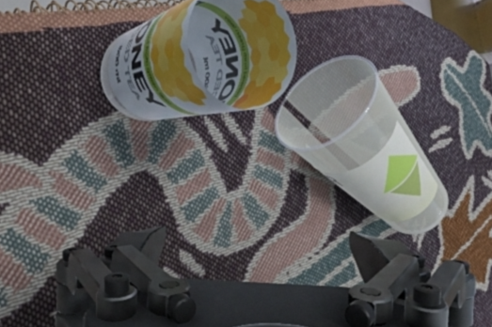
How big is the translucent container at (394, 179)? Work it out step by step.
True size ≈ 15.3 cm
Opposite edges: (308, 71), (400, 232)
Size in the image = √((400 - 308)² + (232 - 71)²) = 185 px
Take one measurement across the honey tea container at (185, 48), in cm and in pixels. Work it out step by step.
True size ≈ 5.7 cm
Opposite edges: (171, 7), (227, 111)
Size in the image = √((227 - 171)² + (111 - 7)²) = 118 px
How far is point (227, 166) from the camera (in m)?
0.347
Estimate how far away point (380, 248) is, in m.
0.183
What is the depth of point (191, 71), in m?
0.200
